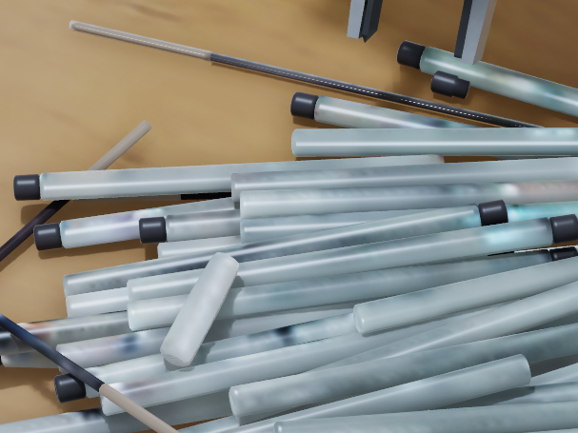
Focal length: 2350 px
How far back from the lens is the point at (x=210, y=271)?
approximately 73.9 cm
For this image, determine the depth of the point at (x=499, y=209).
approximately 76.2 cm
At what distance from the camera does the point at (x=312, y=106) appear?
approximately 81.8 cm
Compute the depth of the point at (x=411, y=144) in camera coordinates.
approximately 79.9 cm
From where this photo was taken, how far away is the black end plug @ (x=448, y=80)?
approximately 82.4 cm
How far does the camera sit from the short cylinder @ (x=201, y=295)?
approximately 73.4 cm
Depth of the point at (x=482, y=354) from the viewer?
approximately 72.5 cm
